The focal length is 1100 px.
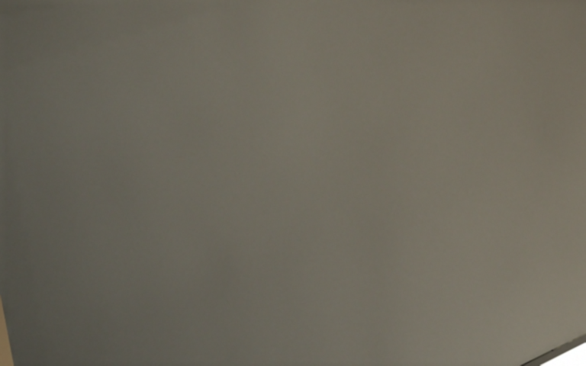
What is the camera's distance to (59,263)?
256.1cm

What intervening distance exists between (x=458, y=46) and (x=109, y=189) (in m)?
1.037

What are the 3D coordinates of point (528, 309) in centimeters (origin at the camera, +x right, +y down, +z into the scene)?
(80.1, 43.0, 374.2)

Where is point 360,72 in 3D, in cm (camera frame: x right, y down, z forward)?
(17.2, -28.1, 280.5)

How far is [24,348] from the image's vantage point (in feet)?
8.594

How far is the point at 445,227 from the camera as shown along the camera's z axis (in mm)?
3290

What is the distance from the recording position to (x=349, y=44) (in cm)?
273.9

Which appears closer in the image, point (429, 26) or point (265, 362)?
point (429, 26)

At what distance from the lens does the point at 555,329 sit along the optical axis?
3.896 metres

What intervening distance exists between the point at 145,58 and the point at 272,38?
33.1 centimetres

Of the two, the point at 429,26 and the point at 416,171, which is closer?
the point at 429,26

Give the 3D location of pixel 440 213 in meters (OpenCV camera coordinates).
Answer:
(0.436, 0.089, 3.244)

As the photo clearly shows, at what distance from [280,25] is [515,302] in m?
1.541

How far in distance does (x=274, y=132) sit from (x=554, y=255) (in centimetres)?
136.8

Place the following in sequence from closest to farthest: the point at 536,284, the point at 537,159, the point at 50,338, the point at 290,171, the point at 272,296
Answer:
1. the point at 50,338
2. the point at 290,171
3. the point at 272,296
4. the point at 537,159
5. the point at 536,284

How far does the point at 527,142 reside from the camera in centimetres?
331.7

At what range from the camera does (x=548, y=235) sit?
3603 millimetres

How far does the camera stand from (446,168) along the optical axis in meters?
3.165

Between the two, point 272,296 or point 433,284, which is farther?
point 433,284

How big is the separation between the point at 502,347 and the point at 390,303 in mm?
650

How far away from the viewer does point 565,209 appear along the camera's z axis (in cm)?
358.7

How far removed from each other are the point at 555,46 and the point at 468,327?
979 millimetres

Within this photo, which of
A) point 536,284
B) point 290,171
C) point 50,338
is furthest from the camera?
point 536,284
